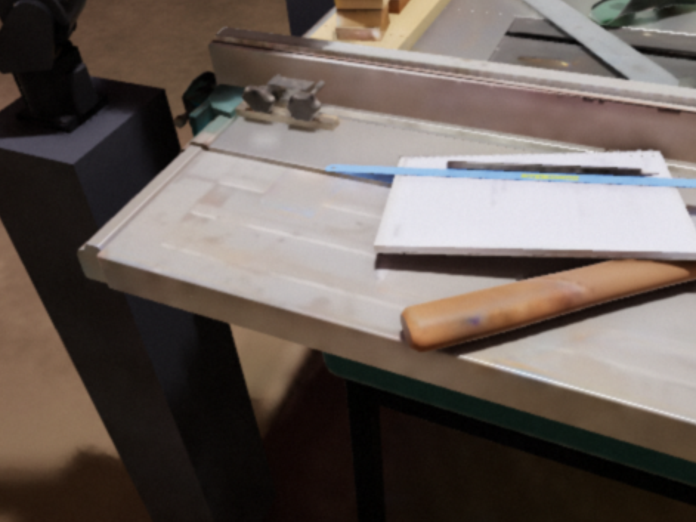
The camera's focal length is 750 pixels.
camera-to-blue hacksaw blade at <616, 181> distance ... 543 millimetres.
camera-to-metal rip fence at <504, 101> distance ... 617 millimetres.
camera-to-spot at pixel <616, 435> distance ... 441 millimetres.
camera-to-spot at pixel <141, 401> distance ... 918 millimetres.
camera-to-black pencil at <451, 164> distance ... 586 millimetres.
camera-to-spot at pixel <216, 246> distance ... 557 millimetres.
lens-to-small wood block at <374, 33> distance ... 746 millimetres.
